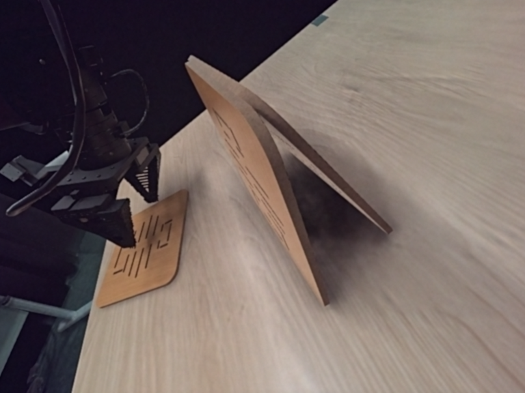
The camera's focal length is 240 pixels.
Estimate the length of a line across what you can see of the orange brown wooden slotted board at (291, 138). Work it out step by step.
True size ≈ 13.7 cm
Opposite edges: (209, 65), (393, 230)
Apparent size = √((393 - 209)² + (230 - 65)²) = 247 px
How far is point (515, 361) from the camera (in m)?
0.102
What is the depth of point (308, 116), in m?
0.279
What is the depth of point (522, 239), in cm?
12.2
